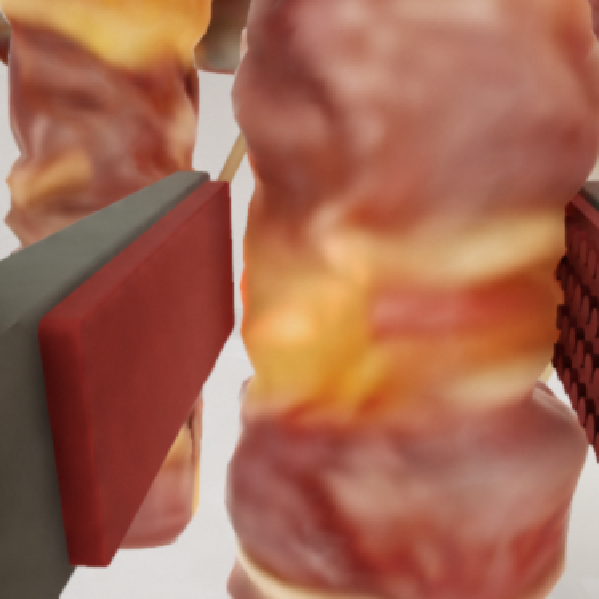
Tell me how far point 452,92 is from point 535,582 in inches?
2.48

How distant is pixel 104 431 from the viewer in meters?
0.06

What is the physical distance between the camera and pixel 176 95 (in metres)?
0.18

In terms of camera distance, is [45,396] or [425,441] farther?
[425,441]

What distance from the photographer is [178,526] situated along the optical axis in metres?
0.20

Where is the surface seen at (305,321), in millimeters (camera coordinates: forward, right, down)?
(94, 1, 3)

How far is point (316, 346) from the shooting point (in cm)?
9.4

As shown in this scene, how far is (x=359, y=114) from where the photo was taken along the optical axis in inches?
3.46

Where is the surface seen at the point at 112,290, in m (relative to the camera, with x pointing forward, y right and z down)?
(0.063, -0.015, -0.001)

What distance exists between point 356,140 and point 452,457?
0.128 feet

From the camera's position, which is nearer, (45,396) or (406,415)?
(45,396)

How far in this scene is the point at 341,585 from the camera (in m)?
0.10

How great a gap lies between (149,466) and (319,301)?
0.03 m

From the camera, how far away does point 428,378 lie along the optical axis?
91mm

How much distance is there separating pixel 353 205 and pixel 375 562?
0.04 metres

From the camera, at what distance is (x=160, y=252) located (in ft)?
0.25

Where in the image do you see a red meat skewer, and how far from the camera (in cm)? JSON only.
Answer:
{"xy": [474, 42], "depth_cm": 8.4}

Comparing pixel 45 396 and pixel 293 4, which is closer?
pixel 45 396
